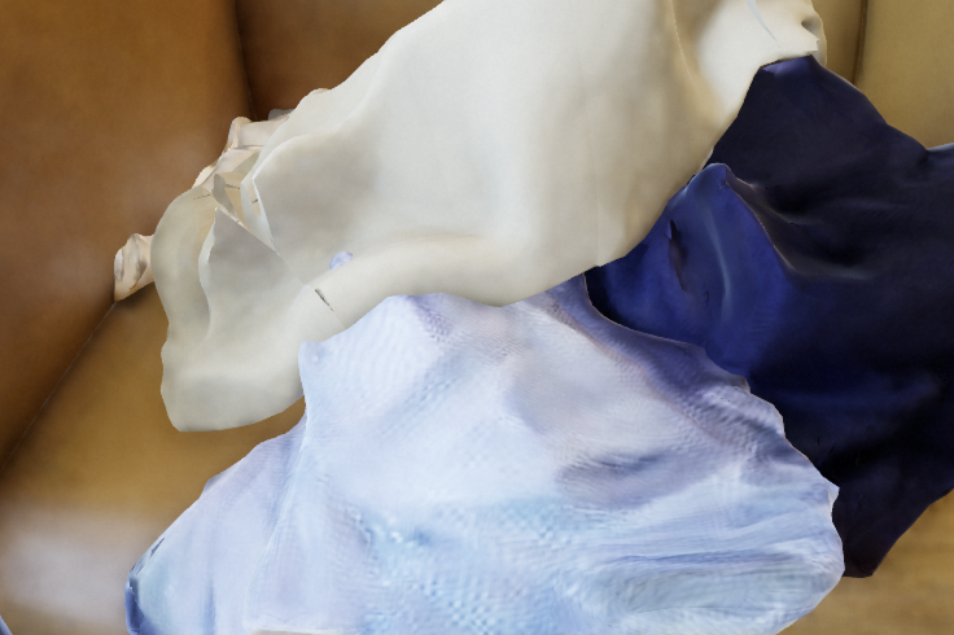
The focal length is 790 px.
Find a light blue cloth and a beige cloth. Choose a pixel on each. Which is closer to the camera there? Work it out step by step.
Light blue cloth: at (350, 587), depth ≈ 24.8 cm
Beige cloth: at (453, 183), depth ≈ 32.3 cm
Compare the depths: 24.8 < 32.3
Closer to the camera: light blue cloth
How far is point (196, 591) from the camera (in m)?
0.30
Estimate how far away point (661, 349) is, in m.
0.30
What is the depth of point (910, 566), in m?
0.30
